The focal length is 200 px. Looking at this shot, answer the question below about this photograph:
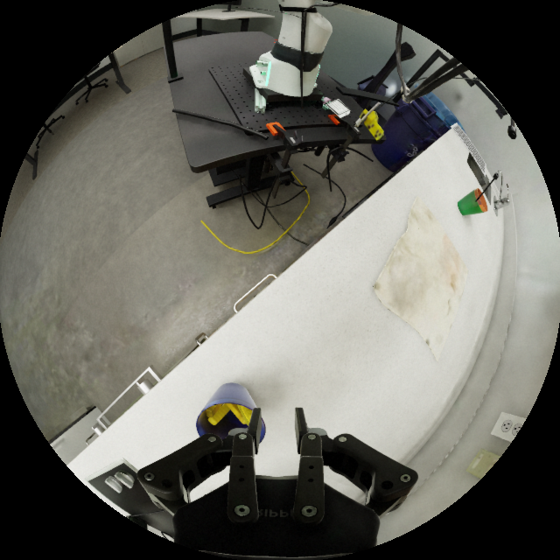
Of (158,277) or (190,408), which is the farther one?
(158,277)

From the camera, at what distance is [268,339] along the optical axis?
0.871 feet

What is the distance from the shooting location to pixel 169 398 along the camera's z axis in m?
0.226

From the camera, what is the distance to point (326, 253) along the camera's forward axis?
29.5cm

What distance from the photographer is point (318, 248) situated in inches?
11.53

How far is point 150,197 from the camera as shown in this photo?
106.0cm

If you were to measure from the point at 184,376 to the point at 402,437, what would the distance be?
0.507m

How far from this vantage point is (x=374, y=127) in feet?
1.263

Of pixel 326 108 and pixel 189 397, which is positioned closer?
pixel 189 397

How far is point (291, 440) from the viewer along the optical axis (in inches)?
10.01

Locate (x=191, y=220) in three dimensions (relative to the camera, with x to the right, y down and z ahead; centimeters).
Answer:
(-56.1, -37.3, 110.6)

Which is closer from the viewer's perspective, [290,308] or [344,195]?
[290,308]

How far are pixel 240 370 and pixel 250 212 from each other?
109.6 cm

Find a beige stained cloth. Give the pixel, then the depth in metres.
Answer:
(423, 282), 0.333 metres

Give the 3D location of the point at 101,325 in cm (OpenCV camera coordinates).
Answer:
(-122.4, 30.8, 91.1)

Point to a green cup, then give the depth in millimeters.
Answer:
[465,204], 378 millimeters

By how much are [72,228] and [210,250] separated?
1.308 m

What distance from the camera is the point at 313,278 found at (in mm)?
287

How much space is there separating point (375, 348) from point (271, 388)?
0.188m
